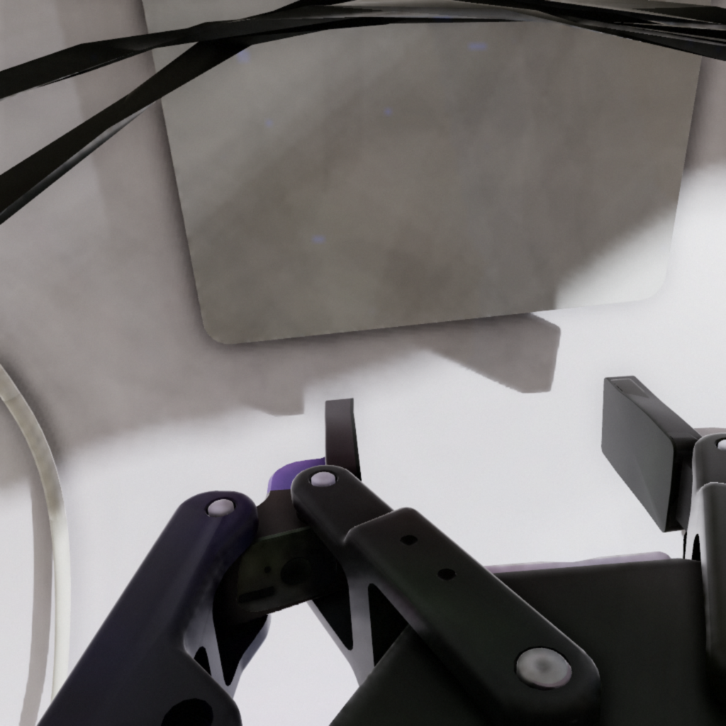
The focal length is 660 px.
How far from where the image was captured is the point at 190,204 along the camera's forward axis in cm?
14.4

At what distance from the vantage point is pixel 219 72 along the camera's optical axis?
0.435ft

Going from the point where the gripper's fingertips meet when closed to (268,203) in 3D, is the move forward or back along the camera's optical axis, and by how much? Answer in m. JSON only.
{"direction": "back", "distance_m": 0.027}

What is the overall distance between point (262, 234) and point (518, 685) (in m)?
0.11

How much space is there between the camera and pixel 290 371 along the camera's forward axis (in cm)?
17.9

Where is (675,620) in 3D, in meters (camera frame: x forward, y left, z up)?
(0.085, -0.040, -0.033)

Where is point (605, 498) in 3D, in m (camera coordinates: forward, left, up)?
(0.207, -0.076, -0.043)

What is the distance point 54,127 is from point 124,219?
0.079 ft

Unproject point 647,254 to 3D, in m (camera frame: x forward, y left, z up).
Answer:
(0.162, -0.070, 0.027)

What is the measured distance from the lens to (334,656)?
9.17 inches

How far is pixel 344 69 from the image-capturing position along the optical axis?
13.5 centimetres

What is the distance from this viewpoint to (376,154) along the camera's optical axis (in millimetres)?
144

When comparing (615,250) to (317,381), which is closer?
(615,250)

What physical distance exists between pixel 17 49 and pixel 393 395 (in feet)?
0.39

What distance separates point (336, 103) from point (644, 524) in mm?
163

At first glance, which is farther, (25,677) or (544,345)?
(25,677)

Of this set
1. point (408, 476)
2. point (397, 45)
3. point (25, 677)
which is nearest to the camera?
point (397, 45)

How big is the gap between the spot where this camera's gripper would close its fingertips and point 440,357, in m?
0.02

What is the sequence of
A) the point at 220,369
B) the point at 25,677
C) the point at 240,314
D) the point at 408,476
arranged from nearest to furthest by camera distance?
the point at 240,314 → the point at 220,369 → the point at 408,476 → the point at 25,677

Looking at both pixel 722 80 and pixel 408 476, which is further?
pixel 408 476

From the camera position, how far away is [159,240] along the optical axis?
0.525 feet

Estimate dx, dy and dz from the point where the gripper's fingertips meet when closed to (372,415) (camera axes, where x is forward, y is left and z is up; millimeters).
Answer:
(15, 27, -1)

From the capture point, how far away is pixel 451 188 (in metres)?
0.15

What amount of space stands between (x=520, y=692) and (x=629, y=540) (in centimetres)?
16.6

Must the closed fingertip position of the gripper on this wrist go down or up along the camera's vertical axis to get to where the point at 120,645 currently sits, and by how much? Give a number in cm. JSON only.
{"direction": "down", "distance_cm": 2.3}

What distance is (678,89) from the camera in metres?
0.14

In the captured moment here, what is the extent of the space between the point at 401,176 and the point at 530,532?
12.5 cm
